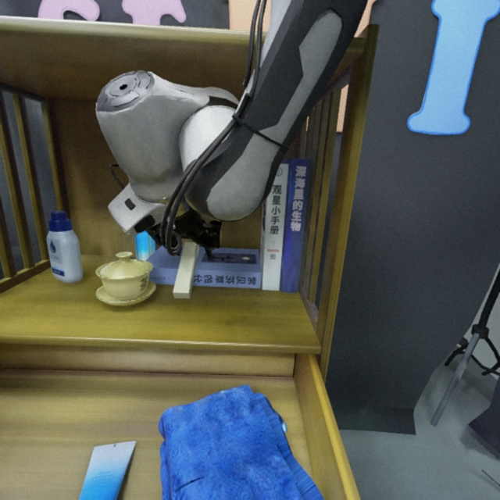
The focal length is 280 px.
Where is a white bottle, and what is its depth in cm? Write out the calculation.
Location: (69, 262)
Edge pixels: (61, 232), (68, 282)
Apparent size = √((68 − 61)² + (282 − 232)²) = 50 px
Actual size ≈ 10.4 cm
Distance = focal length × actual size ÷ apparent size = 280 × 10.4 ÷ 50 = 58.2 cm
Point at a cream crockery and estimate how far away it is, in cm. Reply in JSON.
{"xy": [130, 267], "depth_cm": 48.0}
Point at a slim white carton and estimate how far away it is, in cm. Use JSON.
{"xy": [184, 269], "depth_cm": 55.7}
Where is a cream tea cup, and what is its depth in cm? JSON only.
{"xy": [134, 284], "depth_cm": 47.6}
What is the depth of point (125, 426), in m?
0.41
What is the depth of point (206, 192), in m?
0.29
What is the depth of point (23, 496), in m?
0.32
